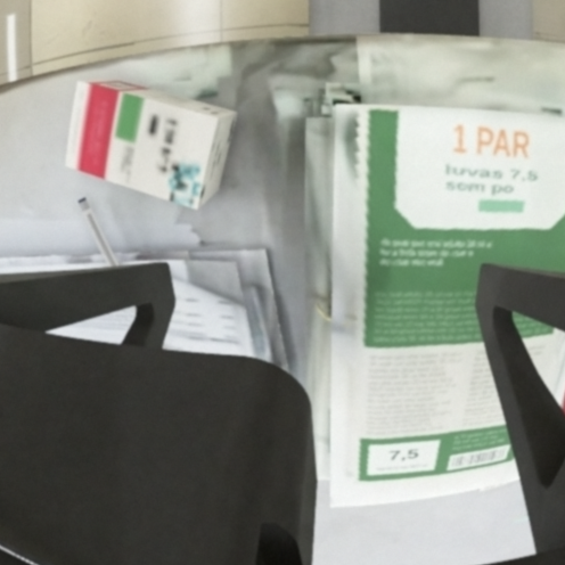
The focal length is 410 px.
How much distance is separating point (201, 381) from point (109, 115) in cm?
20.9

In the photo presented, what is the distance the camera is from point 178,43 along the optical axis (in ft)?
2.922

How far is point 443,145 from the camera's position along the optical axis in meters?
0.139

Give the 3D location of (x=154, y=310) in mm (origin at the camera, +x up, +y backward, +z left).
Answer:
(-8, -110, 35)

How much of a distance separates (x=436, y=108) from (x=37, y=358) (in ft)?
0.488

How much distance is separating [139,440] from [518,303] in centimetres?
8.1

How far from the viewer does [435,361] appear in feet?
0.594

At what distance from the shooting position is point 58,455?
0.086 ft

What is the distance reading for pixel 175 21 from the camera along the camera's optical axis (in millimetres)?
864

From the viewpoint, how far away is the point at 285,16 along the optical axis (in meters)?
0.829

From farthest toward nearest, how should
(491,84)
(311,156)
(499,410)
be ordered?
1. (499,410)
2. (311,156)
3. (491,84)

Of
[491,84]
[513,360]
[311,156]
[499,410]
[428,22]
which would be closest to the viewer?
[513,360]

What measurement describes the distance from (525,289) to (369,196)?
0.278ft

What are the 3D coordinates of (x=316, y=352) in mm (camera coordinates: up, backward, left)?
(-36, -208, -16)

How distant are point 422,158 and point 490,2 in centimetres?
74.3

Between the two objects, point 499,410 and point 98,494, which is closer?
point 98,494

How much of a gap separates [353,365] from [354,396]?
0.020 metres

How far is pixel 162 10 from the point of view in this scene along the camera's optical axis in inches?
33.65

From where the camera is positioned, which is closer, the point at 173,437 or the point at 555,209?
the point at 173,437

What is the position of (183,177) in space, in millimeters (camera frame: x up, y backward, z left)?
(53, -207, 52)

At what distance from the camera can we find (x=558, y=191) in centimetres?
14.1

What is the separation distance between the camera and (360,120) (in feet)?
0.463

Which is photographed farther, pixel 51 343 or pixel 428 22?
pixel 428 22
